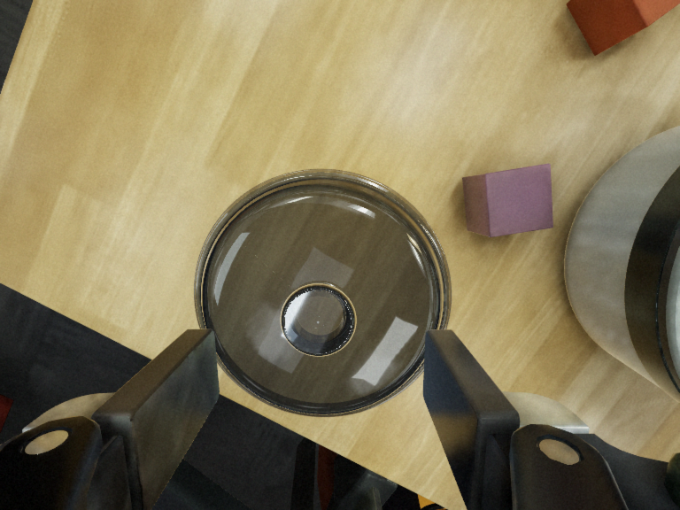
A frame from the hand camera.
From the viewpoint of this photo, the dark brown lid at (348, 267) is 14.1 cm away.
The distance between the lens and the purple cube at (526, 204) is 12.9 cm.
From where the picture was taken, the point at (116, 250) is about 16.2 cm away.
